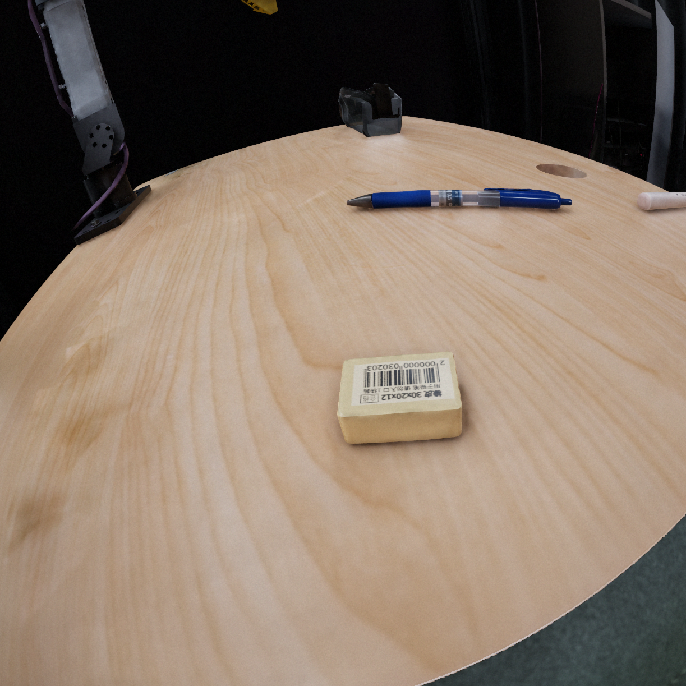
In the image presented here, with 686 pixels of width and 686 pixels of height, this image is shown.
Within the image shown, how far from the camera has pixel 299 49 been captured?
107.0 cm

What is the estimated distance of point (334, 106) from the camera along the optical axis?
1.25 meters

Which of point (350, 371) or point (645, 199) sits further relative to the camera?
point (645, 199)

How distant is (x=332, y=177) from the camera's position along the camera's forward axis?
1.023 ft

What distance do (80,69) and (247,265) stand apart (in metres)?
0.42

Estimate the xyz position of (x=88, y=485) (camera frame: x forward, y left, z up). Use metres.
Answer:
(0.094, 0.085, -0.048)

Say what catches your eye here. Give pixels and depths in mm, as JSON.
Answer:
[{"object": "beige eraser", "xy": [432, 409], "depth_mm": 84}, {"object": "blue pen", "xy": [547, 199], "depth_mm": 190}, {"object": "white marker", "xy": [684, 201], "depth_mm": 183}]

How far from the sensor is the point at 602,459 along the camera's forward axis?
0.07 metres

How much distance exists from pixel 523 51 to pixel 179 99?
53.85 inches

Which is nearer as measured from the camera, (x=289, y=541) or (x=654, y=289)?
(x=289, y=541)

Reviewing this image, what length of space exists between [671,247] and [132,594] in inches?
11.41

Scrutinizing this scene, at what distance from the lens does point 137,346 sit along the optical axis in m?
0.15

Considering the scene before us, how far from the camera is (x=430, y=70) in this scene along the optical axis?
1225 mm

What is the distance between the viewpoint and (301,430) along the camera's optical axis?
10.2 centimetres

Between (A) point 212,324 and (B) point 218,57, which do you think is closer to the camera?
(A) point 212,324

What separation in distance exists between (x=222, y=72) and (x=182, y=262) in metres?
1.37

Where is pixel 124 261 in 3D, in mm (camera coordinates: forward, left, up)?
(251, 178, 67)

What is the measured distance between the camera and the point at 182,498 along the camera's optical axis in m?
0.09
